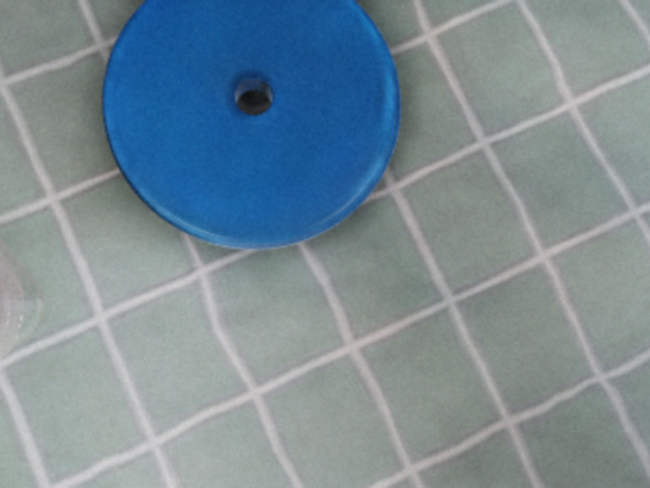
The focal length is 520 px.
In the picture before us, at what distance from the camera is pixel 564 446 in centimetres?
19.5

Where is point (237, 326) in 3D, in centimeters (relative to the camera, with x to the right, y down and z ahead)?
(-3.2, 3.0, 18.8)

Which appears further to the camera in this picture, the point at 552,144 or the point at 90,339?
the point at 552,144

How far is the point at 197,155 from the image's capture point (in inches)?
7.09

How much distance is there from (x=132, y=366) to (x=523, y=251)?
0.15 meters

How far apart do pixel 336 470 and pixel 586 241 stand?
0.410 feet

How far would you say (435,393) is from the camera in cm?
19.2

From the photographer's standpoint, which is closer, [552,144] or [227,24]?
[227,24]

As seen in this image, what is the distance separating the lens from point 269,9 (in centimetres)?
18.9

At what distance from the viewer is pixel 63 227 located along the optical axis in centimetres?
18.5

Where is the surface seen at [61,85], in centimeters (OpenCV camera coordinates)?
(-10.0, -6.0, 18.9)

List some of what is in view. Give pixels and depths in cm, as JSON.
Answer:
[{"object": "blue round disc", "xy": [303, 136], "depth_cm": 18.6}]

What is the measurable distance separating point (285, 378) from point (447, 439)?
0.06 metres

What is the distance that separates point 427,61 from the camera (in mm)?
206

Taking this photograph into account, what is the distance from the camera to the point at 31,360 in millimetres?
178

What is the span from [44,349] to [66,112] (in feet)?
0.29

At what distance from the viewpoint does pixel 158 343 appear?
184mm
